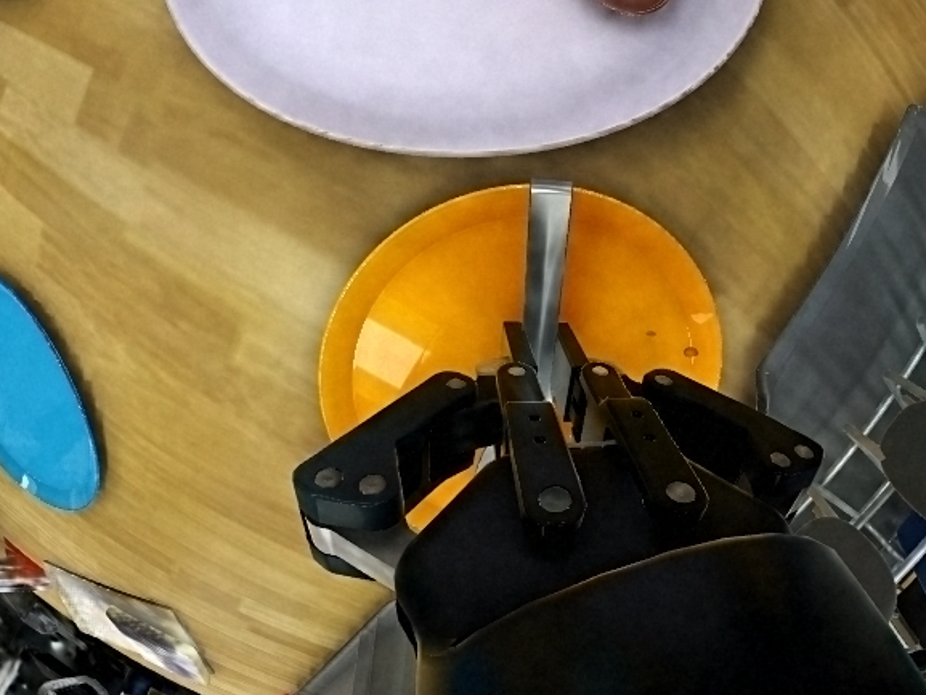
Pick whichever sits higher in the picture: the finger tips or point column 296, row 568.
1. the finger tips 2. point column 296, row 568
1
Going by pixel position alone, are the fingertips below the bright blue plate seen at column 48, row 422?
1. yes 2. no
2
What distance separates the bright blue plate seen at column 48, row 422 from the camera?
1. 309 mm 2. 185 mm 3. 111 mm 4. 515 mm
2
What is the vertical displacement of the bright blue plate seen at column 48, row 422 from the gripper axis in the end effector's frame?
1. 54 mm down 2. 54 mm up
1
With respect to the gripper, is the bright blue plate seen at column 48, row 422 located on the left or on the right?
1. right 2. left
2
